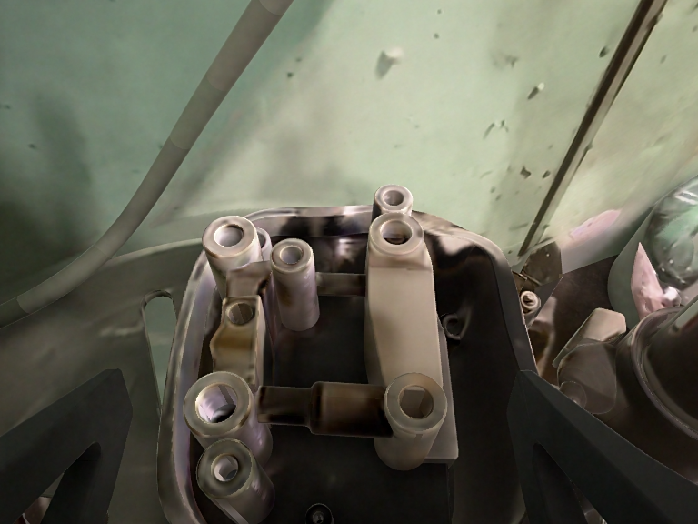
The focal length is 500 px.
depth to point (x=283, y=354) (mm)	164
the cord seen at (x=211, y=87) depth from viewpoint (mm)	160
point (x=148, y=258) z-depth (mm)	251
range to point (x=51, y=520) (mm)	90
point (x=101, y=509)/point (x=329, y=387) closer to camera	point (x=101, y=509)
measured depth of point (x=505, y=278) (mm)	169
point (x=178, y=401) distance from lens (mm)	142
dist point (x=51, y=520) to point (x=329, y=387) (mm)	62
